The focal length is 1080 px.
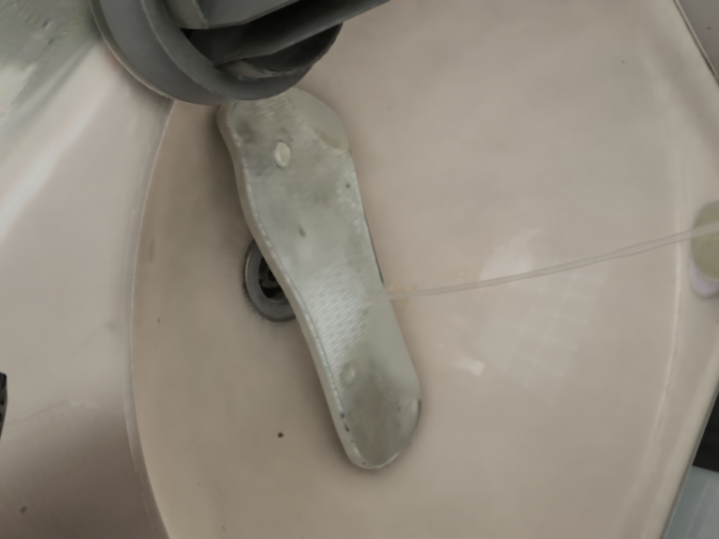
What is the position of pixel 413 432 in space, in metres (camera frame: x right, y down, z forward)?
(0.037, 0.113, 0.749)

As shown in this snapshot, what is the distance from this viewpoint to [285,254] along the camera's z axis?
65.1cm

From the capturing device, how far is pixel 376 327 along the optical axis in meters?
0.720

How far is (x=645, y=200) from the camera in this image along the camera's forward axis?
0.762 m

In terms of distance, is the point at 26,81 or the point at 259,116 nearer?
the point at 26,81

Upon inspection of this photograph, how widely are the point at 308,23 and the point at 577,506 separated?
47.0 cm

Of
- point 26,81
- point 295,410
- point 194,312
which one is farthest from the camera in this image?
point 295,410

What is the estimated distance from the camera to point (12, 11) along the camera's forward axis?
17.25 inches

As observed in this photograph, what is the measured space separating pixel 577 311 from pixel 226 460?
289 millimetres

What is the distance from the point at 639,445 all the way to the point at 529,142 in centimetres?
22.8

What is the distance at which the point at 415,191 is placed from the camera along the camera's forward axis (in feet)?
2.547

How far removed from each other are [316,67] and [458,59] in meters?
0.104

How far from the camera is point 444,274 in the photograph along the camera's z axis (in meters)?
0.792

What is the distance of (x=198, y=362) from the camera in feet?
2.162

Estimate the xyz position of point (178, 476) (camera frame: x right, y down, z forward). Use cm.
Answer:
(-9.9, 11.3, 59.3)

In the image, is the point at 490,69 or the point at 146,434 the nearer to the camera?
the point at 146,434

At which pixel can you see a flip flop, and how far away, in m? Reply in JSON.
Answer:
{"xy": [287, 213], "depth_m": 0.654}

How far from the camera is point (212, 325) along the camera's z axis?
67.7 cm
